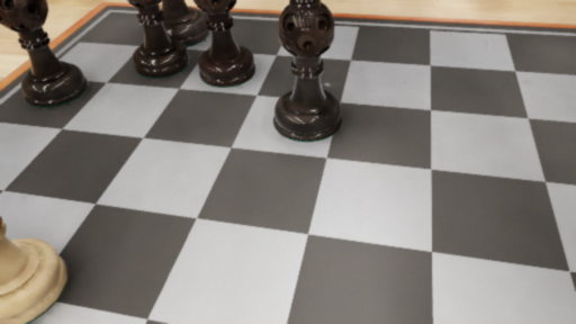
* **the spot at (34,315) distance from lens:** 5.3 inches
* **the dark pawn at (150,56) range from camera:** 9.2 inches
* **the spot at (8,162) depth from viewpoint:** 7.5 inches
* **the dark pawn at (150,56) ↔ the spot at (34,315) distance:** 5.5 inches
* **distance between the spot at (308,147) and the spot at (546,215):** 3.4 inches
* **lens-to-spot at (170,110) distance:** 8.4 inches
* **the spot at (511,83) camera range:** 8.5 inches
